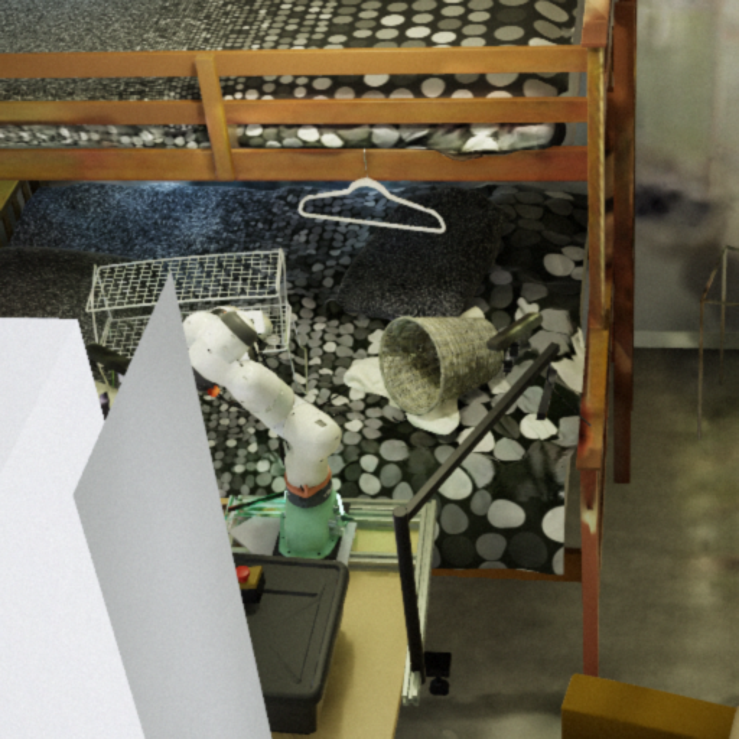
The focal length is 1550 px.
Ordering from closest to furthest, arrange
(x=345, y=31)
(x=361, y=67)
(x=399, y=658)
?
(x=399, y=658) → (x=361, y=67) → (x=345, y=31)

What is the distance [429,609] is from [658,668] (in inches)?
29.22

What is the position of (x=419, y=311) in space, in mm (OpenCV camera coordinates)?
(152, -179, 4732)

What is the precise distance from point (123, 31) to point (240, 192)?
1.039 meters

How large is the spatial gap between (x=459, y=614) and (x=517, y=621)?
0.184 metres

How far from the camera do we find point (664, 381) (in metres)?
5.669

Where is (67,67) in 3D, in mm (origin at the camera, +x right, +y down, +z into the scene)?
(-822, -822, 4207)

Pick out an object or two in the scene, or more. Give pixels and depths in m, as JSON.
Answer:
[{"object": "cream cloth", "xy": [358, 374], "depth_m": 4.601}, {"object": "woven wicker basket", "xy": [474, 370], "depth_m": 4.410}, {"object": "white clothes hanger", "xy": [370, 182], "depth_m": 4.278}]

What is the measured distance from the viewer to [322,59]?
13.362ft

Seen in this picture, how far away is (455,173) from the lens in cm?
423.1

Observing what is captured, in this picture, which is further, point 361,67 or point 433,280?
point 433,280

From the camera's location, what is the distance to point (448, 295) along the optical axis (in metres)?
4.740

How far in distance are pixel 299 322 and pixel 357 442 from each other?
63.3 cm

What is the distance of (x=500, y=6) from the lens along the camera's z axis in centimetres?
447.3

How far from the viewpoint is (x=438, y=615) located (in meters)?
4.886

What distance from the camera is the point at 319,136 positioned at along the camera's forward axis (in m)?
4.231

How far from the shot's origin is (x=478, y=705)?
15.073ft

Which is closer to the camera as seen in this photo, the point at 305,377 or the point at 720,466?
the point at 305,377
